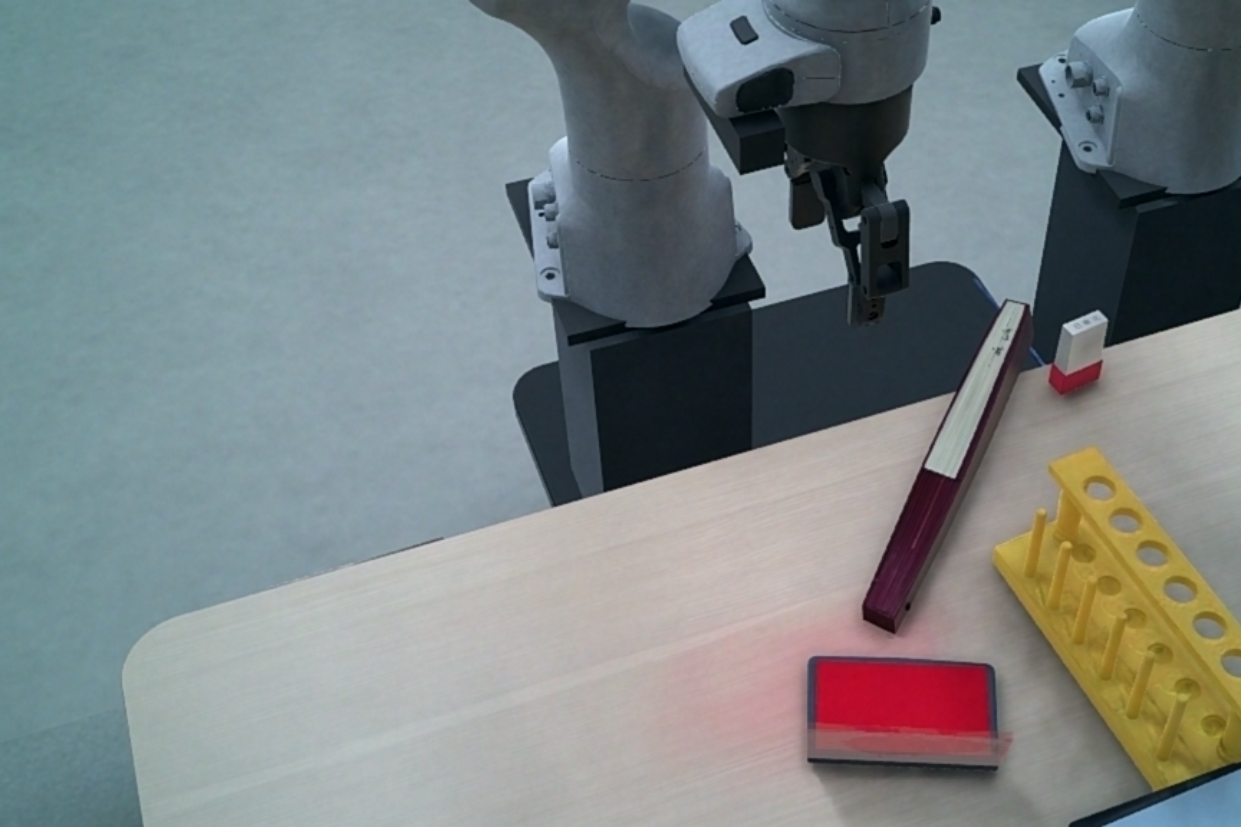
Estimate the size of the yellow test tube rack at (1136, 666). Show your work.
Actual size ~ 20.6 cm
Edges: (1037, 510), (1240, 761)
Size in pixels = sqrt((1240 - 1037)**2 + (761 - 510)**2) = 323 px
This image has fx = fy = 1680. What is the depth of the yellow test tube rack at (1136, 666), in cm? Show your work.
Depth = focal length * actual size / size in pixels = 1680 * 20.6 / 323 = 107.1 cm
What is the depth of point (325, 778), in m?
1.093
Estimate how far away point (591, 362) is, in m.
1.371
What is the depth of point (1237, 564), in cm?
120.7
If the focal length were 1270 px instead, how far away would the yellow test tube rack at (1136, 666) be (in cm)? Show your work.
Depth = focal length * actual size / size in pixels = 1270 * 20.6 / 323 = 81.0 cm
